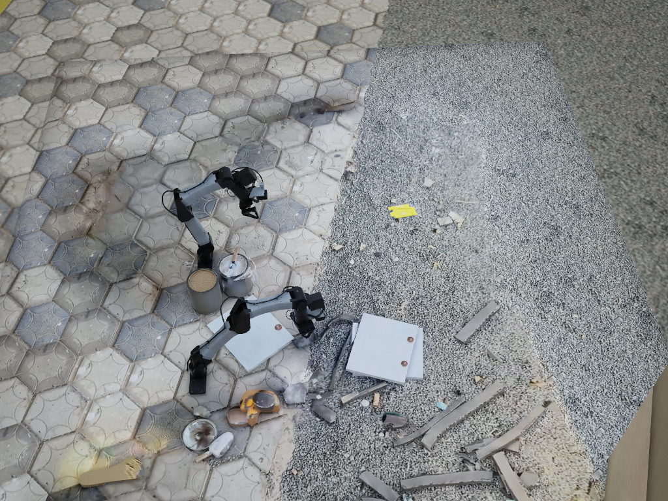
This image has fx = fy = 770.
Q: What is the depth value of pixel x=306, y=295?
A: 3.15 meters
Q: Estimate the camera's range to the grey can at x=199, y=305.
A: 3.43 meters
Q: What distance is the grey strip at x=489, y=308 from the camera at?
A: 3.47 meters
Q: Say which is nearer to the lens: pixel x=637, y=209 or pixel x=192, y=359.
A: pixel x=192, y=359
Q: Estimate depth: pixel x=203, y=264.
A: 3.63 meters
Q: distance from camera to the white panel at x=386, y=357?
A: 3.28 meters
